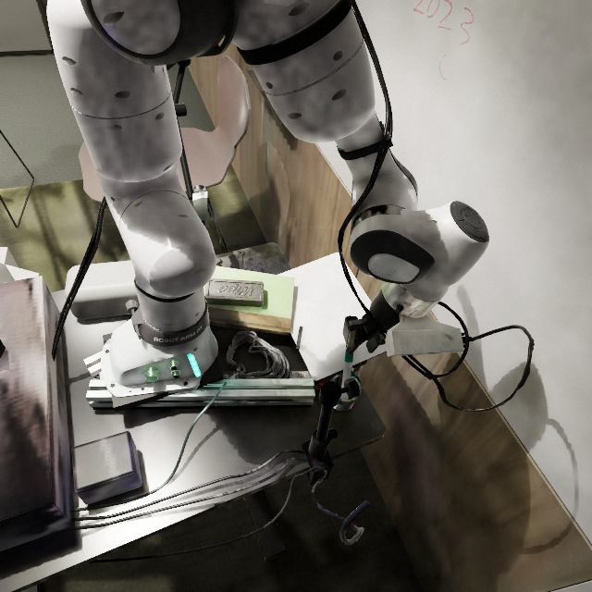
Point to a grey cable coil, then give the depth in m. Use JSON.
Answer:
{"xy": [237, 340], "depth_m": 0.972}

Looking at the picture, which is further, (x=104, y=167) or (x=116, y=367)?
(x=116, y=367)

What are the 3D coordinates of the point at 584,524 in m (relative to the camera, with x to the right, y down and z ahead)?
(0.507, 0.401, 0.784)

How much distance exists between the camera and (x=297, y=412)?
90.3 cm

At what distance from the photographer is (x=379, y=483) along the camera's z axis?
1639 millimetres

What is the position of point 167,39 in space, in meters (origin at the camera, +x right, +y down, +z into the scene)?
(-0.101, -0.203, 0.352)

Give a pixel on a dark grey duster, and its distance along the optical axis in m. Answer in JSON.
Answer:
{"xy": [223, 287], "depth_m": 0.964}

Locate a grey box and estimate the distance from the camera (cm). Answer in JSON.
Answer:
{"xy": [111, 466], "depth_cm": 73.2}

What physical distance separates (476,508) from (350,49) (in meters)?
1.077

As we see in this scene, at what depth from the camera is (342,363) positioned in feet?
3.056

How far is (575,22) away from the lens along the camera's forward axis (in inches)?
24.38

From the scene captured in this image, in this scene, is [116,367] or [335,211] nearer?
[116,367]

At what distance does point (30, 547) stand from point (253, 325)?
1.763 ft

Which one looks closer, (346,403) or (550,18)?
(550,18)

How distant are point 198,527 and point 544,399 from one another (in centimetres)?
122.1

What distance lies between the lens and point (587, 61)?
2.016 feet

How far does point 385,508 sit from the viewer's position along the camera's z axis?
162.0 centimetres

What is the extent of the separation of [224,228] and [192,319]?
182.4cm

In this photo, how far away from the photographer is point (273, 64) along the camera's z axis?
410 millimetres

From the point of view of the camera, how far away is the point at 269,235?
239.7 cm
